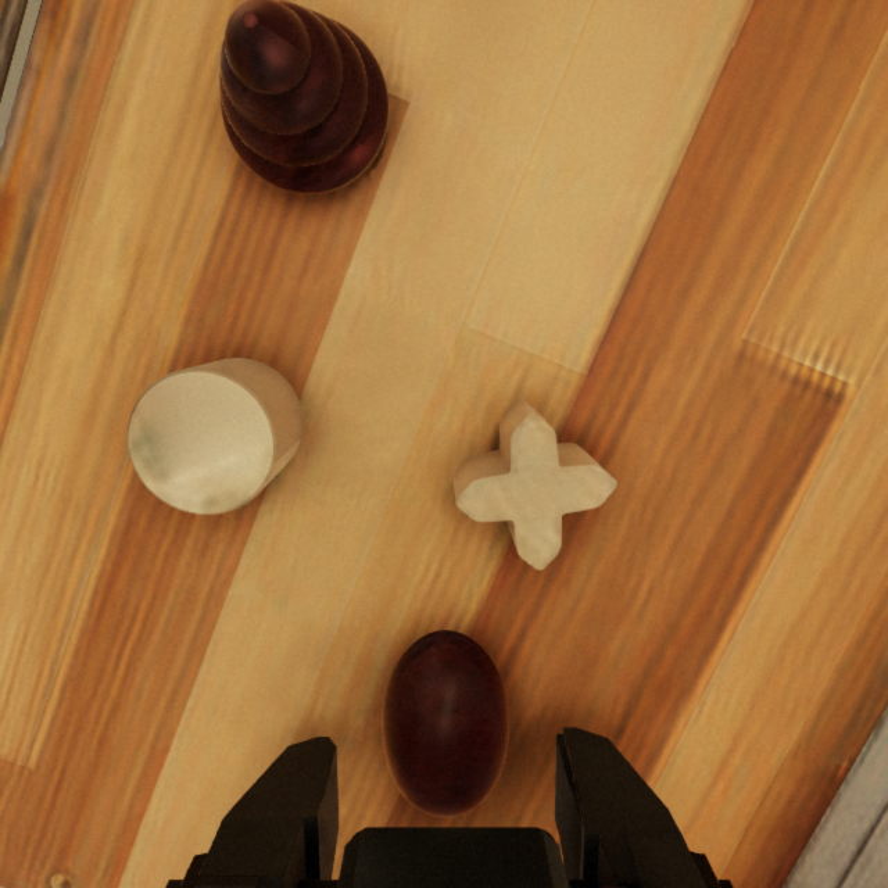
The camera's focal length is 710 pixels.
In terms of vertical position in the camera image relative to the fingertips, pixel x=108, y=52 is further up.
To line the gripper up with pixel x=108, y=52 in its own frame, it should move 7 centimeters to the left and 16 centimeters up.
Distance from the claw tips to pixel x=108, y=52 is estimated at 18 centimeters.
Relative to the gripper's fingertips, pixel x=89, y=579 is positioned 9 centimeters to the left, 4 centimeters up and 2 centimeters forward.
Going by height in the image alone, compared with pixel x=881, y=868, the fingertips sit higher.
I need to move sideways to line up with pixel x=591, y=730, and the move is 4 centimeters to the right.
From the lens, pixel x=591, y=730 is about 18 centimeters away.
